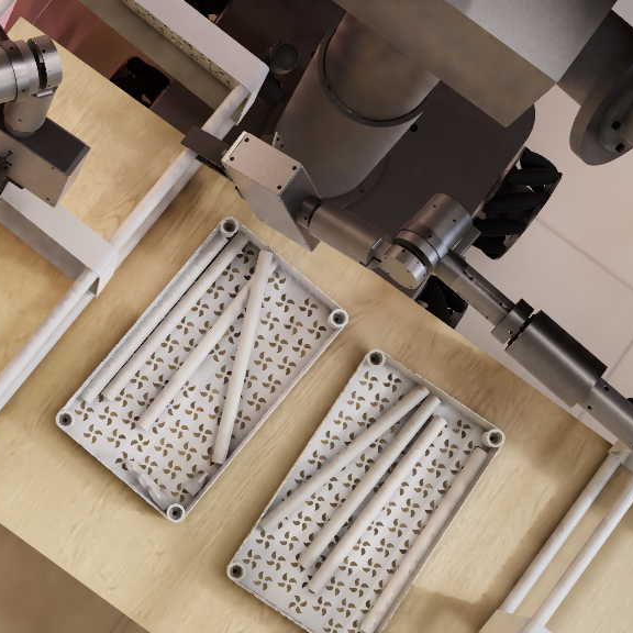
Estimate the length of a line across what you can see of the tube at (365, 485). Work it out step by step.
Actual span ≈ 26.3 cm
Edges: (302, 565), (436, 397)
Apparent span = √((436 - 302)² + (565 - 397)²) = 215 px
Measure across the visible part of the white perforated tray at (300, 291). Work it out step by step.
Actual span ≈ 33.5 cm
Edges: (114, 473), (290, 265)
Apparent span = √((290 - 114)² + (473 - 265)²) = 272 px
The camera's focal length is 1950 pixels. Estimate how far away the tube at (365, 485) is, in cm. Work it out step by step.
Depth = focal length · actual span / apparent span = 1950 · 26.3 / 215 = 238.5 cm
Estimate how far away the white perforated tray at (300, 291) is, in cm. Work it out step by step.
Depth = focal length · actual span / apparent span = 1950 · 33.5 / 272 = 240.2 cm
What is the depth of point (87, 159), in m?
2.416
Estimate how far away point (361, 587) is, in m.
2.373
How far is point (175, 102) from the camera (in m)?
2.970
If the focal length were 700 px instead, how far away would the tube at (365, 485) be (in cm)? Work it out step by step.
Depth = focal length · actual span / apparent span = 700 · 26.3 / 215 = 85.6 cm
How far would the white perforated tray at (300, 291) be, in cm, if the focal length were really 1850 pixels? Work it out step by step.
Depth = focal length · actual span / apparent span = 1850 · 33.5 / 272 = 227.8 cm
